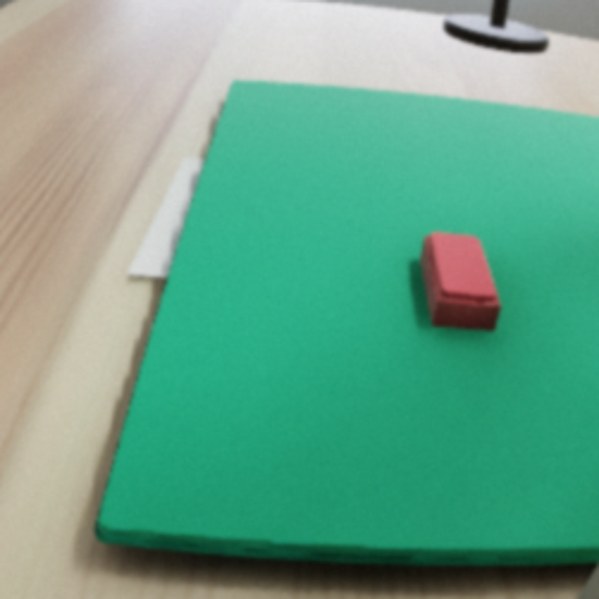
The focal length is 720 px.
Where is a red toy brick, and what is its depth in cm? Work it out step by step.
Position in the image: (457, 289)
Opposite edges: (424, 288), (491, 276)
Size in pixels = √((491 − 424)² + (288 − 276)²) = 68 px
Physical size ≈ 1.7 cm
Depth = focal length × physical size ÷ size in pixels = 720 × 1.7 ÷ 68 = 18.0 cm
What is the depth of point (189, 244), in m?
0.197
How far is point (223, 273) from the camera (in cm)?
18.6
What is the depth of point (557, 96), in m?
0.382
